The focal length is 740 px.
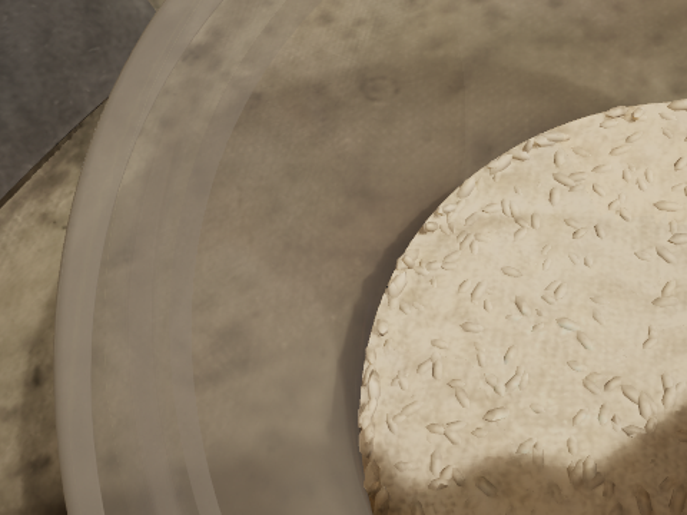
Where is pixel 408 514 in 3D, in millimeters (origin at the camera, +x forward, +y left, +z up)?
(115, -10, -40)

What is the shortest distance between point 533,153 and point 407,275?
1.30 inches

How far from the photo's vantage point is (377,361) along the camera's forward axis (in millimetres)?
128

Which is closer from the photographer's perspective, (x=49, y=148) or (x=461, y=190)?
(x=461, y=190)

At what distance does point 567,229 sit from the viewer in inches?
5.08

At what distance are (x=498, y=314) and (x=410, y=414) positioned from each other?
0.075 feet

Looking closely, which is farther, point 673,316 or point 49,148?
point 49,148

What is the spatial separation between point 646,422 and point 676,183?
43 mm

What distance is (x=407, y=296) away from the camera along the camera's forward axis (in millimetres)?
132

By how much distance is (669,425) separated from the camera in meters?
0.112

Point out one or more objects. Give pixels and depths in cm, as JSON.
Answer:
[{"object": "beige speckled food", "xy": [644, 156], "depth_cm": 13.1}]

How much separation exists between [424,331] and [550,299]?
0.022 meters

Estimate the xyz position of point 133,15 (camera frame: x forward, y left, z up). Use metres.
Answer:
(0.189, 0.053, 0.061)

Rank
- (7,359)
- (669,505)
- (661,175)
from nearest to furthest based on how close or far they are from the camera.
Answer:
(669,505), (661,175), (7,359)

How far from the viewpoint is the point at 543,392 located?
118 millimetres

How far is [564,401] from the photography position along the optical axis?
0.383ft

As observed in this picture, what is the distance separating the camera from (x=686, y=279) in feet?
0.396

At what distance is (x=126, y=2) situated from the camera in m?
0.190
